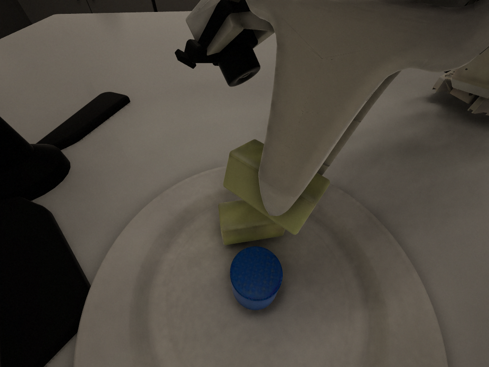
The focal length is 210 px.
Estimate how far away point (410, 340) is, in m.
0.093
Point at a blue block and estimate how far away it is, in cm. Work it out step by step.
Position in the image: (254, 265)
Endpoints: (256, 246), (256, 310)
Apparent size = 310 - 246 = 64 px
Actual size: about 3.1 cm
Depth = focal length * actual size / apparent size = 210 * 3.1 / 64 = 10.2 cm
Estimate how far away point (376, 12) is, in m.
0.031
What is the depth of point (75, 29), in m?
0.483
